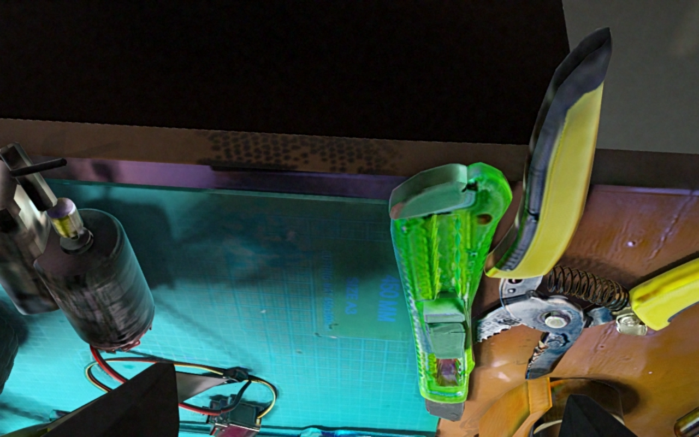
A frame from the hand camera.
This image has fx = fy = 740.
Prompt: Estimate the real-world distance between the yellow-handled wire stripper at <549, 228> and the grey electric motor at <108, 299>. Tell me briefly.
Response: The distance is about 0.14 m.

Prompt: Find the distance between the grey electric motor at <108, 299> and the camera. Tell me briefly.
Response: Somewhere near 0.24 m.

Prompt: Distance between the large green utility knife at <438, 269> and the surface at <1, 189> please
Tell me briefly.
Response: Just about 0.14 m.

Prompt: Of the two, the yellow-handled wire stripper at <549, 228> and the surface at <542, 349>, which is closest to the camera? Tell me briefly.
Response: It looks like the yellow-handled wire stripper at <549, 228> is nearer.

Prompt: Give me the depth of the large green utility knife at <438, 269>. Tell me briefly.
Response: That's 0.25 m.

